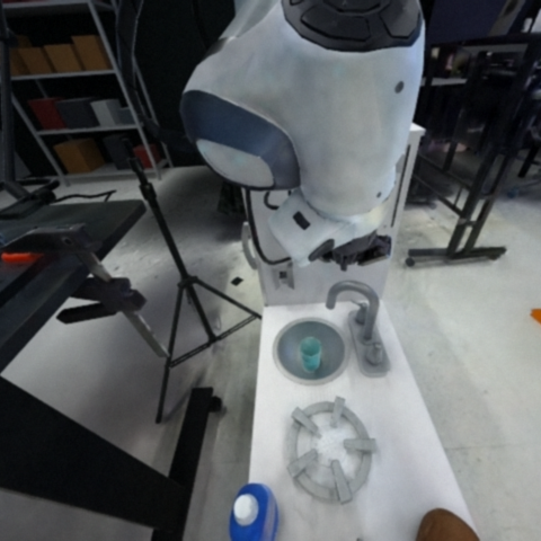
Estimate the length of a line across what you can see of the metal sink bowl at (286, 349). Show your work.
Actual size: about 16.4 cm
Edge pixels: (272, 351), (350, 351)
Size in pixels = 350 - 272 = 78 px
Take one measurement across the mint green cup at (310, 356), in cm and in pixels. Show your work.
Actual size: about 7.3 cm
Edge pixels: (310, 337), (310, 370)
Size in pixels = 370 - 337 = 33 px
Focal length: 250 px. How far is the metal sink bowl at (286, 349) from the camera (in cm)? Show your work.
Distance = focal length * actual size / size in pixels = 250 * 16.4 / 78 = 52.6 cm
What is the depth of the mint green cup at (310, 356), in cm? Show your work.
Distance = focal length * actual size / size in pixels = 250 * 7.3 / 33 = 55.3 cm
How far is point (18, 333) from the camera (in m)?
0.223
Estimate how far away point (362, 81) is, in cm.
12.4
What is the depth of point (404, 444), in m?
0.402
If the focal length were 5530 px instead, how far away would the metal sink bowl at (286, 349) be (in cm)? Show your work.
Distance = focal length * actual size / size in pixels = 5530 * 16.4 / 78 = 1162.7 cm
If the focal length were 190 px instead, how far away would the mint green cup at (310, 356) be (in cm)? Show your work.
Distance = focal length * actual size / size in pixels = 190 * 7.3 / 33 = 42.0 cm
